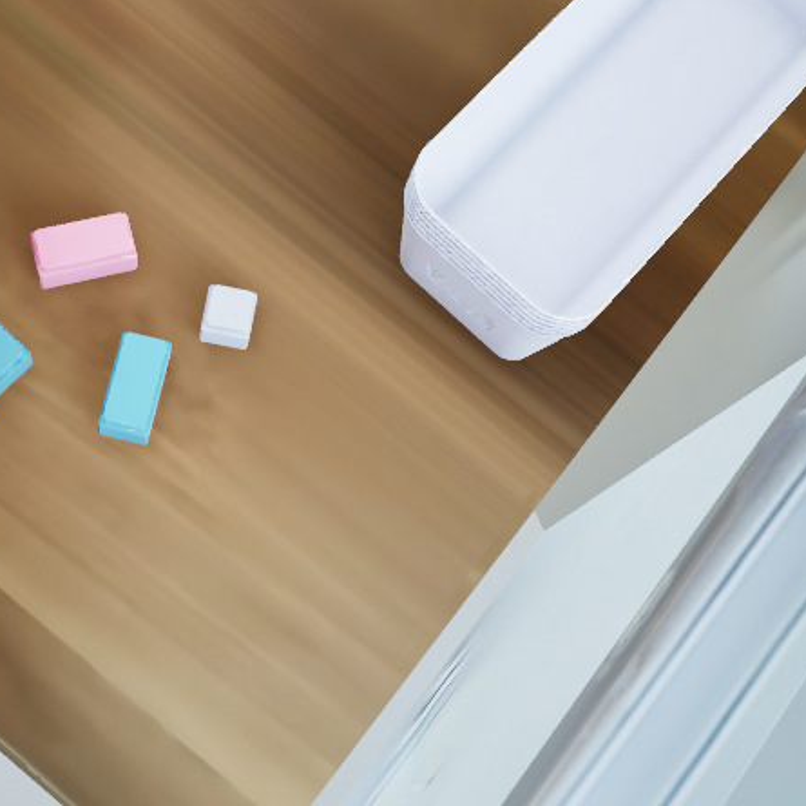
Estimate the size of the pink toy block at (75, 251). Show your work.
Actual size ≈ 4.1 cm
Edges: (34, 260), (133, 239)
Size in pixels = √((133 - 34)² + (260 - 239)²) = 101 px
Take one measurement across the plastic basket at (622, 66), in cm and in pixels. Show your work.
Actual size ≈ 9.0 cm
Edges: (573, 0), (743, 153)
Size in pixels = √((743 - 573)² + (153 - 0)²) = 229 px
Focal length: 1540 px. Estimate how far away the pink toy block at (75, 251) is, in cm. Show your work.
Depth = focal length · actual size / size in pixels = 1540 · 4.1 / 101 = 62.5 cm
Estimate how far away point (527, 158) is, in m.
0.661
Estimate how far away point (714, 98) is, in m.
0.683
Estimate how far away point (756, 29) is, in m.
0.698
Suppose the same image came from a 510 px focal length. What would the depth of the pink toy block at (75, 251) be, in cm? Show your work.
Depth = focal length · actual size / size in pixels = 510 · 4.1 / 101 = 20.7 cm
